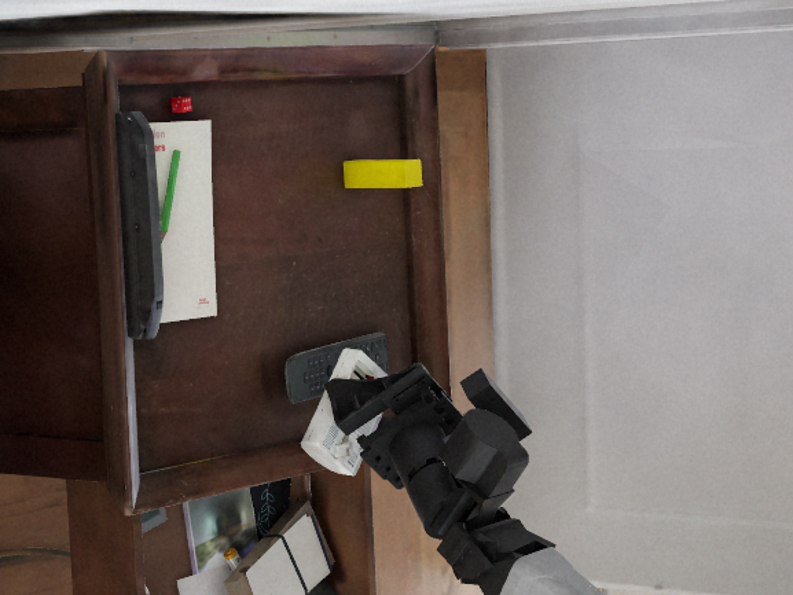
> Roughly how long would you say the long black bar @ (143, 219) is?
Around 0.21 m long.
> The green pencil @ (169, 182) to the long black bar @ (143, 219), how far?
Somewhere around 0.08 m.
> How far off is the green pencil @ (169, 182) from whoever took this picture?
Approximately 2.24 m.
